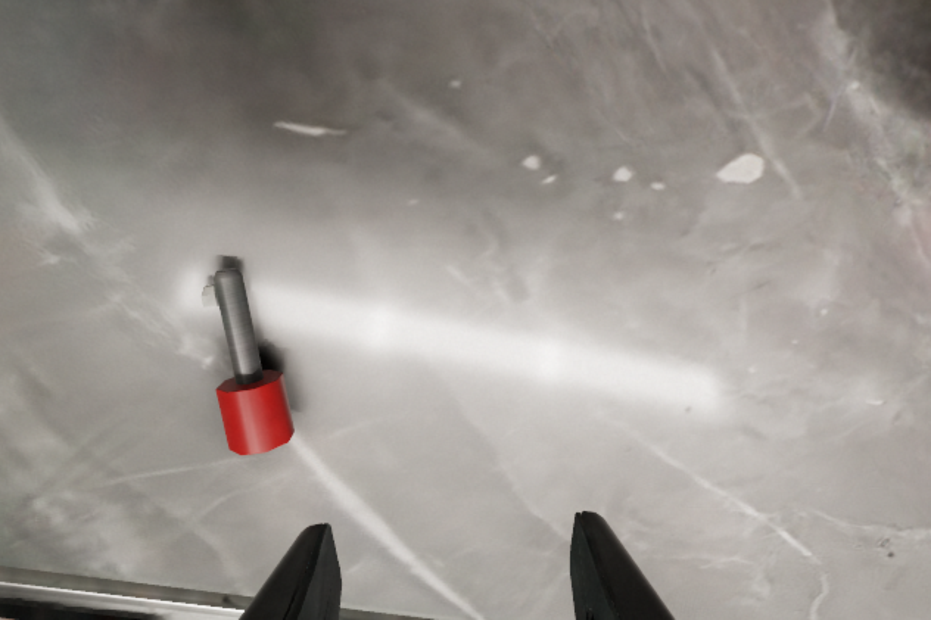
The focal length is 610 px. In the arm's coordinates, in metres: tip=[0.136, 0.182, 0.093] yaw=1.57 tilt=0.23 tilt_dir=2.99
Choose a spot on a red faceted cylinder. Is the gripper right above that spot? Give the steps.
Red faceted cylinder: pixel (246, 420)
Where the gripper would land: (442, 317)
Error right in the image ≈ -0.058 m
Error up in the image ≈ -0.022 m
Image right, in the arm's axes = (cos(yaw), sin(yaw)) = (cos(1.57), sin(1.57)) = (0.001, 1.000)
Image up, in the arm's axes = (-sin(yaw), cos(yaw)) = (-1.000, 0.001)
Move = error right × image right + error up × image up = -0.058 × (0.001, 1.000) + (-0.022) × (-1.000, 0.001) = (0.022, -0.058) m
Goal = tip + move = (0.136, 0.182) + (0.022, -0.058) = (0.158, 0.124) m
Distance to move = √(0.022² + (-0.058)²) = 0.062 m
Lined up (within 0.02 m)? 0.062 ≥ 0.02, so no
